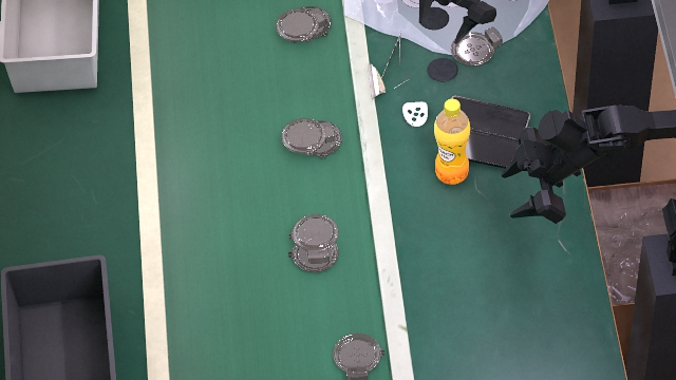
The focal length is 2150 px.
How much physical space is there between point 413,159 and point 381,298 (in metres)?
0.339

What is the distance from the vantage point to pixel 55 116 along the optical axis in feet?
14.546

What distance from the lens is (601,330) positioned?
4.069 m

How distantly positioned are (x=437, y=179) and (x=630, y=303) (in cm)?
57.4

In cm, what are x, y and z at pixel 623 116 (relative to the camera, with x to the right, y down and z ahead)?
(50.1, -12.9, 377.5)

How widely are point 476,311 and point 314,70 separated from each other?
69.7cm

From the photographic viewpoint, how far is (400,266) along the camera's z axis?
4.176 meters

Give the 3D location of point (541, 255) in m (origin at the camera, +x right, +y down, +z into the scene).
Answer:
(0.395, 0.128, 4.177)

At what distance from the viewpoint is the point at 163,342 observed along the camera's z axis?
160.96 inches

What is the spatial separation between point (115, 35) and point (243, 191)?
0.498 meters

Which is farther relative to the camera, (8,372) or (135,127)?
(135,127)

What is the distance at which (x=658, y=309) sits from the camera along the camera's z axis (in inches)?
163.60

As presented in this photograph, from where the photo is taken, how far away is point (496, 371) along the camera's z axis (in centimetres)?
402.6

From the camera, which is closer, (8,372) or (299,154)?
(8,372)

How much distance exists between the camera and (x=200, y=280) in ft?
13.754

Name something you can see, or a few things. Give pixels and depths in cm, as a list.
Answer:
- orange drink bottle (455, 132): 414.9 cm
- grey-brown metallic component (307, 236): 420.9 cm

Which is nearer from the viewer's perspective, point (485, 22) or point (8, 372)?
point (8, 372)

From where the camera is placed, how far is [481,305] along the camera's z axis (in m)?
4.114
